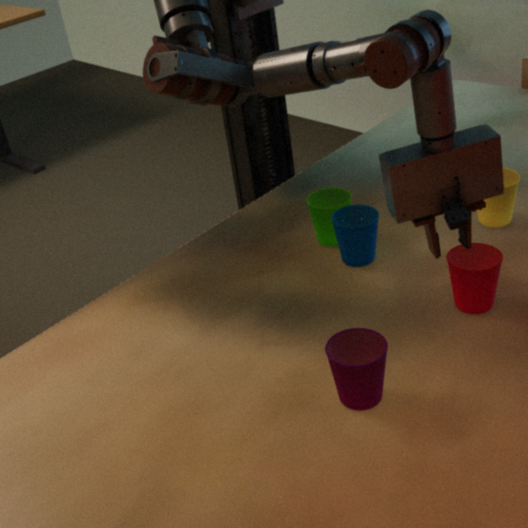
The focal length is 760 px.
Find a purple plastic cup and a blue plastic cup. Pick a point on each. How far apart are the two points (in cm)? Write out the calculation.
Purple plastic cup: at (356, 366), depth ≈ 88.2 cm
Blue plastic cup: at (350, 237), depth ≈ 117.8 cm
Offset across the image ≈ 16.3 cm
Depth offset = 117.8 - 88.2 = 29.6 cm
Distance = √(offset across the image² + depth offset²) = √(16.3² + 29.6²) = 33.8 cm
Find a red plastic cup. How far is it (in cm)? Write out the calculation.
Position in the image: (478, 266)
Edge pixels: (463, 311), (477, 243)
Span in the image = √((477 - 463)² + (311 - 243)²) = 69 px
Physical span ≈ 10.0 cm
Distance = focal length · physical span / span in the image = 760 · 10.0 / 69 = 110.1 cm
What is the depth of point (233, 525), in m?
0.811
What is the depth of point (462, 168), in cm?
94.7
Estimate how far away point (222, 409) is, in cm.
97.1
